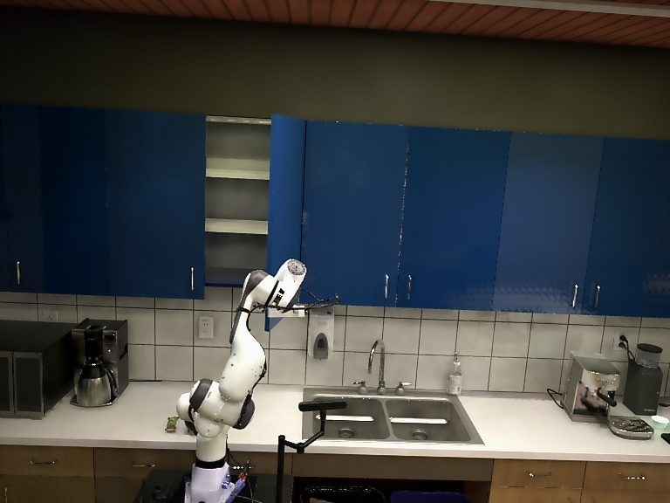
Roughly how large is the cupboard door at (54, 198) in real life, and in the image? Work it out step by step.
Actual size ≈ 83.0 cm
Edges: (52, 106), (57, 294)
Apparent size = √((57 − 52)² + (294 − 106)²) = 188 px
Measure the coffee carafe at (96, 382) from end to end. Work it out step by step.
Actual size ≈ 19.0 cm
Edges: (96, 366), (96, 406)
Apparent size = 406 − 366 = 40 px
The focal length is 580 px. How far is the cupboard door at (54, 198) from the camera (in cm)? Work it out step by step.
Depth = focal length × actual size ÷ apparent size = 580 × 83.0 ÷ 188 = 256.1 cm
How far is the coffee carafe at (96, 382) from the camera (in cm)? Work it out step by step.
Depth = focal length × actual size ÷ apparent size = 580 × 19.0 ÷ 40 = 275.5 cm
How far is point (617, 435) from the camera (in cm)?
276.8
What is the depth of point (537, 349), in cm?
317.1
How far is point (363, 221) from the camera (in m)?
2.623
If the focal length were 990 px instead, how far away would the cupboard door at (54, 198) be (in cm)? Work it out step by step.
Depth = focal length × actual size ÷ apparent size = 990 × 83.0 ÷ 188 = 437.1 cm
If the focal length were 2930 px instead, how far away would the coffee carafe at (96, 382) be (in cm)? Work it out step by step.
Depth = focal length × actual size ÷ apparent size = 2930 × 19.0 ÷ 40 = 1391.8 cm
